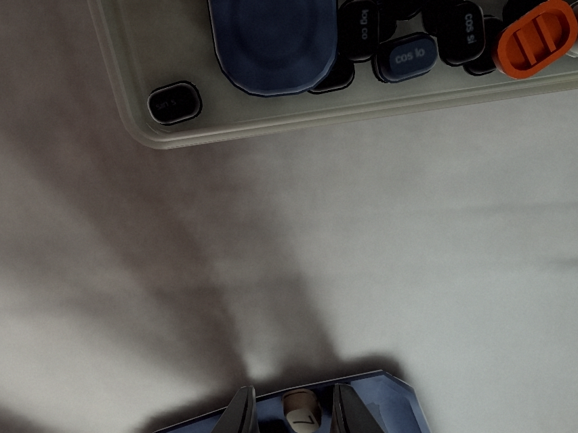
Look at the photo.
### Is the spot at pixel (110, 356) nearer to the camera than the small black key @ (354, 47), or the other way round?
The small black key @ (354, 47) is closer.

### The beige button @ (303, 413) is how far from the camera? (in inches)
Roughly 3.4 in.

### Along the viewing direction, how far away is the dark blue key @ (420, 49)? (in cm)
I'd say 5.8 cm.

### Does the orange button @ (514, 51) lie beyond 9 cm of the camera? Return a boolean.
false

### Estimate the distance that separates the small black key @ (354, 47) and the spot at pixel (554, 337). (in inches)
roughly 3.2 in

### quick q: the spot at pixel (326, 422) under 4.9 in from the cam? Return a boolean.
true

